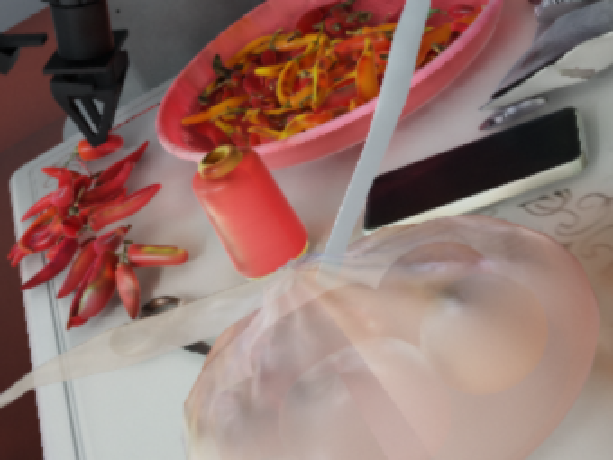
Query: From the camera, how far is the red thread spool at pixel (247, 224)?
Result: 97.4 cm
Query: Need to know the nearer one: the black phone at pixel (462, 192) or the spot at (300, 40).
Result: the black phone at pixel (462, 192)
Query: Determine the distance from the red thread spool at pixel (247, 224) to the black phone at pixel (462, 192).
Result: 16.1 cm
